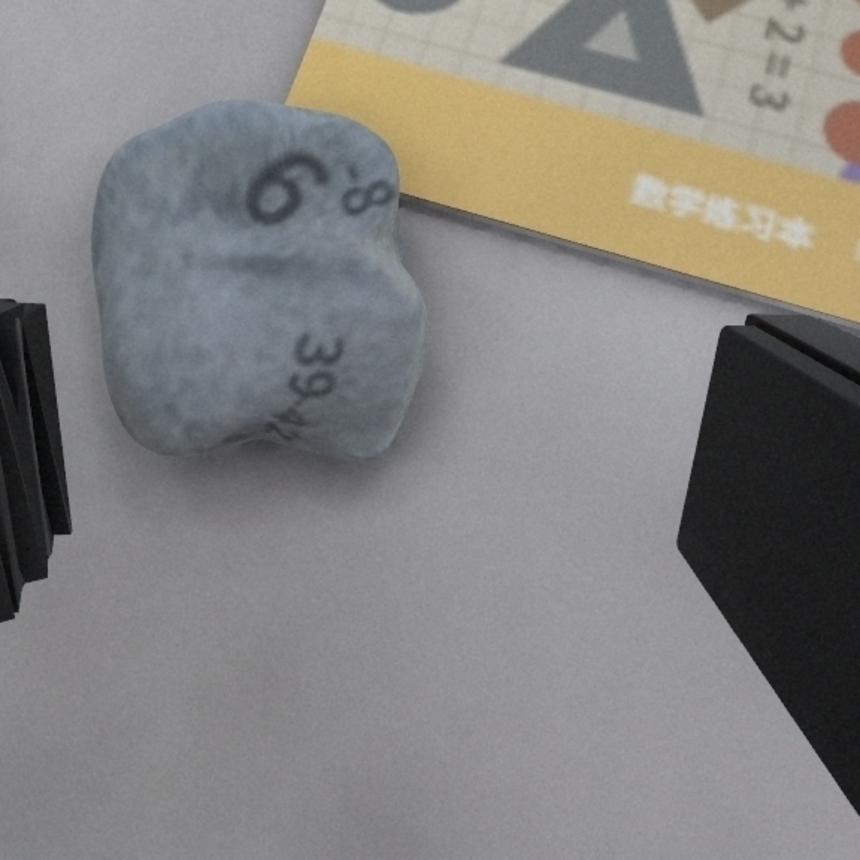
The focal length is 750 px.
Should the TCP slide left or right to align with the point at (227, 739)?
Left.
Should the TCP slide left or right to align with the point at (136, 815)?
Left.
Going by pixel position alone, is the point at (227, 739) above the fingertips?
No.
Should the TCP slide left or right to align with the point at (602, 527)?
Right.
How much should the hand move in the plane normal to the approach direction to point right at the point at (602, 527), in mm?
60 mm right, 67 mm down.
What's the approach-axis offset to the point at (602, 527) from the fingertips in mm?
Approximately 96 mm.
